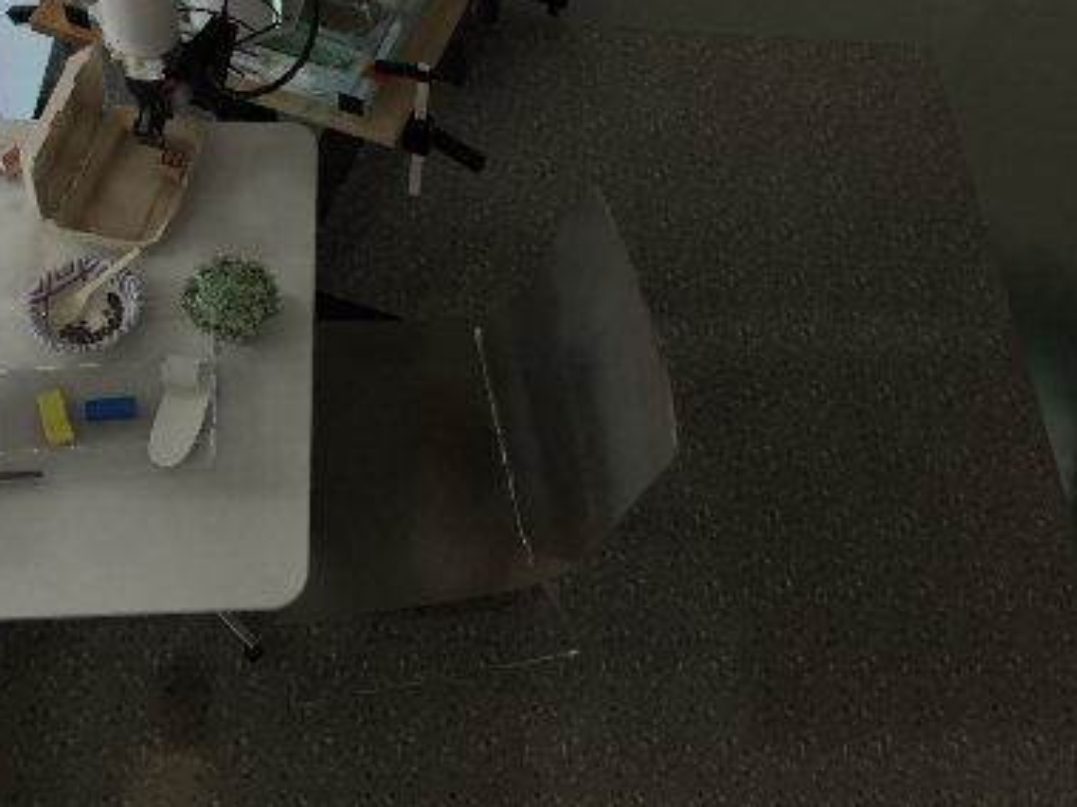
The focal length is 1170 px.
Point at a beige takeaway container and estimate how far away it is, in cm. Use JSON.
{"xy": [98, 197], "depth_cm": 169.4}
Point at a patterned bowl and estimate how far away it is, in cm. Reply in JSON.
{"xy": [69, 277], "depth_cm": 159.5}
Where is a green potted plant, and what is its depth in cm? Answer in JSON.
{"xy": [223, 279], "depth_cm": 151.7}
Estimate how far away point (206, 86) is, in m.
1.47
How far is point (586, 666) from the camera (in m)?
2.13
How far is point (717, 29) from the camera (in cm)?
306.9
